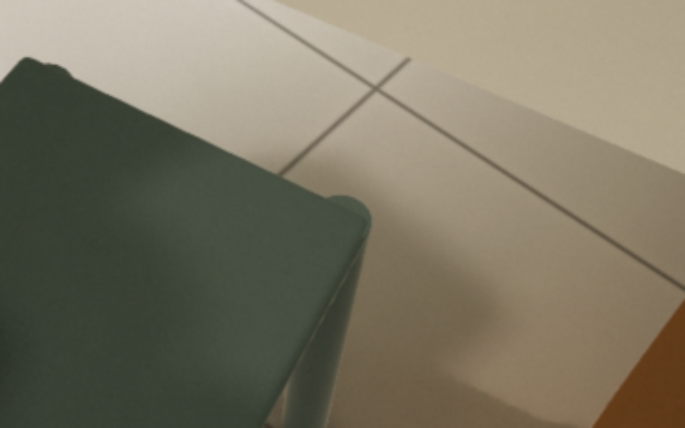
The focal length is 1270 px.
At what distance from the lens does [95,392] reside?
738mm

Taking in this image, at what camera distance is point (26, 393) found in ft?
2.392

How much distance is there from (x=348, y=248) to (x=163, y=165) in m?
0.137

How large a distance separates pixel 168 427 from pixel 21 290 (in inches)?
5.07

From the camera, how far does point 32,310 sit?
30.03 inches

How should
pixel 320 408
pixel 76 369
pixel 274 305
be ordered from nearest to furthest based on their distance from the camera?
pixel 76 369, pixel 274 305, pixel 320 408

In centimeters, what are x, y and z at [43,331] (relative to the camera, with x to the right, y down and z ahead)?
(-18.0, 7.1, 75.6)

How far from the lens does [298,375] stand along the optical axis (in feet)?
3.303

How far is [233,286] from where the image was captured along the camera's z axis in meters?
0.800

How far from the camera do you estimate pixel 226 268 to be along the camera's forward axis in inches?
31.78

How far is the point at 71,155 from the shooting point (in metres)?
0.839

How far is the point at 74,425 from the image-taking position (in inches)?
28.47

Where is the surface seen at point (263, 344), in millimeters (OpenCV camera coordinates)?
(-49, 80, 779)

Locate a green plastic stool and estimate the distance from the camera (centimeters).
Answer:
(200, 279), 79.9 centimeters

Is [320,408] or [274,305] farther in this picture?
[320,408]

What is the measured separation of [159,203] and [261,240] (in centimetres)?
7.1

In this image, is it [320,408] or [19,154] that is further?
[320,408]

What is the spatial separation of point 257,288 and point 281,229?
0.050 metres
